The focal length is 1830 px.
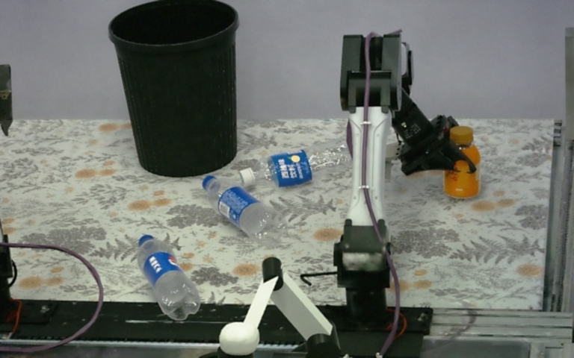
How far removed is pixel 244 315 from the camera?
2.889 metres

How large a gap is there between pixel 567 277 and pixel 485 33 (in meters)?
0.667

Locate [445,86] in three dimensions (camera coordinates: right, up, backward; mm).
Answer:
(306, 179, -3534)

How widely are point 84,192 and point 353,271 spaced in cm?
72.1

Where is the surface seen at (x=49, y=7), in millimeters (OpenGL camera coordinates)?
(-466, 337, -3584)

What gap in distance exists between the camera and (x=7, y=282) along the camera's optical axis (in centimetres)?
292.3

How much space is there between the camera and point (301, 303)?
2160mm

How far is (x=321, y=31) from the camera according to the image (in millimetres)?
3521

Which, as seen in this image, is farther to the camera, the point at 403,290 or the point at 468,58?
the point at 468,58

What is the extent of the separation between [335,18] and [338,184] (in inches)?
15.19

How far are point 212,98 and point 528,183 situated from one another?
0.586m

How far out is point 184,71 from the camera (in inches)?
127.84

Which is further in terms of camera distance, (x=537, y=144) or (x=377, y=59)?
(x=537, y=144)

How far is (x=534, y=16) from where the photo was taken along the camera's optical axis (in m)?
3.441

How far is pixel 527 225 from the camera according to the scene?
3094 mm

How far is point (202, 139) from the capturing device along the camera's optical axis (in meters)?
3.327

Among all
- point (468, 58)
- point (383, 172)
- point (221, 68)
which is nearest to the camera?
point (383, 172)
